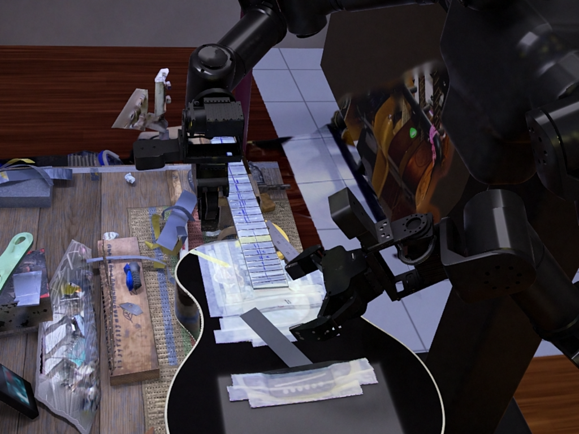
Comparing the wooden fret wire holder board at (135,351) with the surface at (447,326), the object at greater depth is the surface at (447,326).
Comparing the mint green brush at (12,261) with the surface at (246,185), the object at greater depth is the surface at (246,185).
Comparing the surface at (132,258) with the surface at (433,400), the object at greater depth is the surface at (132,258).
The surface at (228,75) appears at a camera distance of 118.2 cm.
